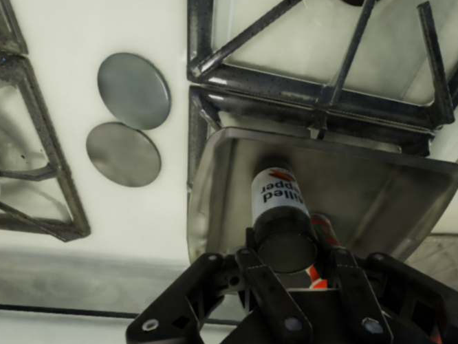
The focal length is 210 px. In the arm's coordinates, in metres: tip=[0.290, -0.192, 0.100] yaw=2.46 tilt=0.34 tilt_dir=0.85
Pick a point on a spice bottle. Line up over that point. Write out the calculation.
Spice bottle: at (270, 190)
Where the gripper would land: (271, 187)
Gap right in the picture ~ -0.007 m
Gap up in the picture ~ 0.033 m
Picture right, in the arm's axes = (cos(yaw), sin(yaw)) = (cos(2.46), sin(2.46)) = (-0.777, 0.630)
Picture up, in the arm's axes = (-sin(yaw), cos(yaw)) = (-0.630, -0.777)
Move = gap right * picture right + gap up * picture up = -0.007 * (-0.777, 0.630) + 0.033 * (-0.630, -0.777) = (-0.015, -0.030) m
New position = tip + move = (0.290, -0.192) + (-0.015, -0.030) = (0.275, -0.222) m
Distance to move = sqrt((-0.015)**2 + (-0.030)**2) = 0.034 m
Lined up to begin with (within 0.02 m)? 0.034 >= 0.02, so no
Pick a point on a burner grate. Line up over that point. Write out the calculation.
Burner grate: at (208, 65)
Where the gripper would land: (271, 187)
Gap right in the picture ~ -0.059 m
Gap up in the picture ~ 0.113 m
Picture right, in the arm's axes = (cos(yaw), sin(yaw)) = (cos(2.46), sin(2.46)) = (-0.777, 0.630)
Picture up, in the arm's axes = (-sin(yaw), cos(yaw)) = (-0.630, -0.777)
Move = gap right * picture right + gap up * picture up = -0.059 * (-0.777, 0.630) + 0.113 * (-0.630, -0.777) = (-0.025, -0.125) m
New position = tip + move = (0.290, -0.192) + (-0.025, -0.125) = (0.265, -0.317) m
Distance to move = sqrt((-0.025)**2 + (-0.125)**2) = 0.127 m
Lined up to begin with (within 0.02 m)? 0.127 >= 0.02, so no
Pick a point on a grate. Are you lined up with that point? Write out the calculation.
Grate: at (205, 103)
Where the gripper would land: (271, 187)
Gap right in the picture ~ -0.067 m
Gap up in the picture ~ 0.082 m
Picture right, in the arm's axes = (cos(yaw), sin(yaw)) = (cos(2.46), sin(2.46)) = (-0.777, 0.630)
Picture up, in the arm's axes = (-sin(yaw), cos(yaw)) = (-0.630, -0.777)
Move = gap right * picture right + gap up * picture up = -0.067 * (-0.777, 0.630) + 0.082 * (-0.630, -0.777) = (0.000, -0.106) m
New position = tip + move = (0.290, -0.192) + (0.000, -0.106) = (0.290, -0.298) m
Distance to move = sqrt(0.000**2 + (-0.106)**2) = 0.106 m
Lined up (within 0.02 m)? 0.106 >= 0.02, so no
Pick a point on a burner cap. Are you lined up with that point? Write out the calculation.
Burner cap: at (120, 161)
Where the gripper would land: (271, 187)
Gap right in the picture ~ -0.171 m
Gap up in the picture ~ 0.017 m
Picture right, in the arm's axes = (cos(yaw), sin(yaw)) = (cos(2.46), sin(2.46)) = (-0.777, 0.630)
Picture up, in the arm's axes = (-sin(yaw), cos(yaw)) = (-0.630, -0.777)
Move = gap right * picture right + gap up * picture up = -0.171 * (-0.777, 0.630) + 0.017 * (-0.630, -0.777) = (0.122, -0.121) m
New position = tip + move = (0.290, -0.192) + (0.122, -0.121) = (0.412, -0.313) m
Distance to move = sqrt(0.122**2 + (-0.121)**2) = 0.172 m
Lined up (within 0.02 m)? 0.172 >= 0.02, so no
